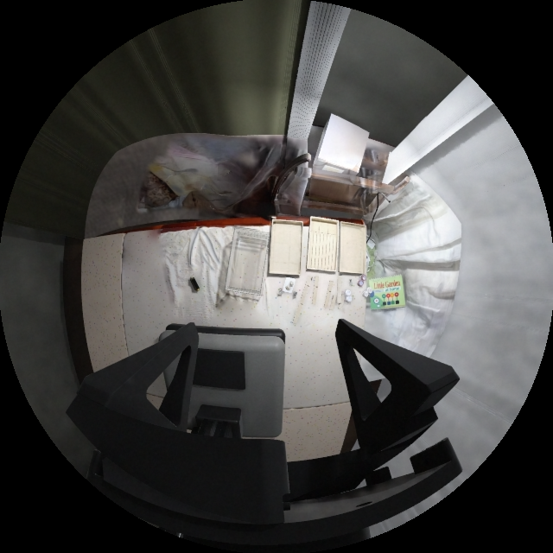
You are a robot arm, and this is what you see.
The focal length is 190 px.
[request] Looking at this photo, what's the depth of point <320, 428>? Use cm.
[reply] 79.9 centimeters
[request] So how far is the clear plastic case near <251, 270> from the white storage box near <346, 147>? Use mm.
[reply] 550 millimeters
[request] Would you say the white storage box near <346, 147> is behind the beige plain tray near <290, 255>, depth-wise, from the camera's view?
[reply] no
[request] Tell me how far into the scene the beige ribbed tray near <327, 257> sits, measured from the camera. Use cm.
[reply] 78.9 centimeters
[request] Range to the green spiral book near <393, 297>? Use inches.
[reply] 32.3 inches
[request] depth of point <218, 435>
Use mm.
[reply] 437 millimeters
